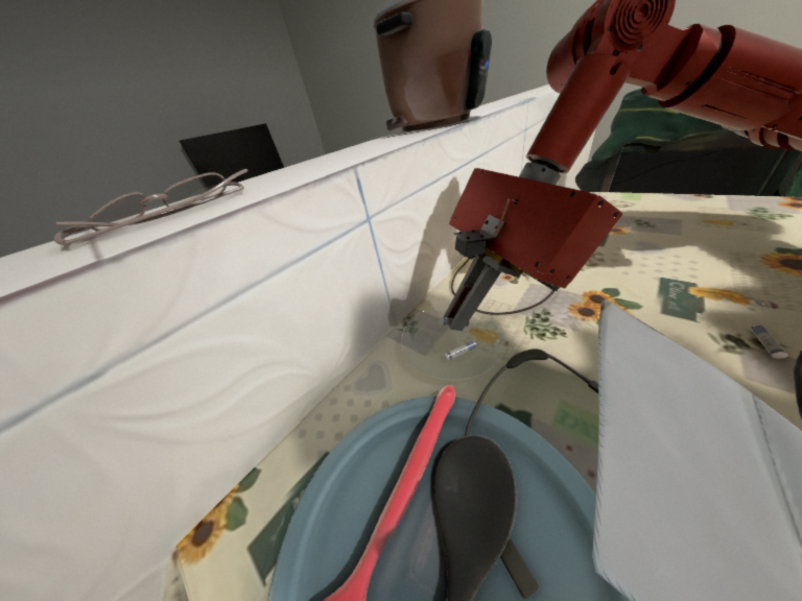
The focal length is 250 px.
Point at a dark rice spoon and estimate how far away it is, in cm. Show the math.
Location: (482, 514)
Endpoints: (437, 518), (514, 518)
Size in pixels = 514 - 437 = 77 px
Real size ≈ 6.1 cm
Depth = focal length × real size / size in pixels = 250 × 6.1 / 77 = 19.8 cm
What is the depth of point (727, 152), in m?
0.735
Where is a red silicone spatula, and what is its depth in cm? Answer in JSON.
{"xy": [427, 434], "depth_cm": 25.1}
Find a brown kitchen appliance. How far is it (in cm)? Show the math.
Location: (440, 47)
Endpoints: (381, 69), (490, 55)
Size in pixels = √((490 - 381)² + (69 - 55)²) = 110 px
Real size ≈ 17.0 cm
Depth = focal length × real size / size in pixels = 250 × 17.0 / 110 = 38.6 cm
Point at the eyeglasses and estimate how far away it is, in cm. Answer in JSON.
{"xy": [118, 218], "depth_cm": 21.4}
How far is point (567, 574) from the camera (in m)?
0.179
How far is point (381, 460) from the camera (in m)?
0.258
